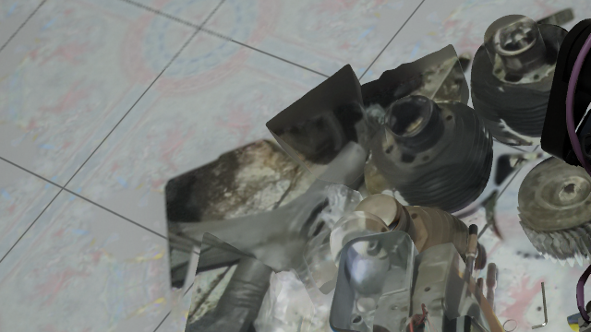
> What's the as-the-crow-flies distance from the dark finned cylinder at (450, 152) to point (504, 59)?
approx. 0.12 m
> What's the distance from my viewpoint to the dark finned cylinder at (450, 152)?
approx. 2.42 m
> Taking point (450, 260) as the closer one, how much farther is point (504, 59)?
approx. 0.37 m
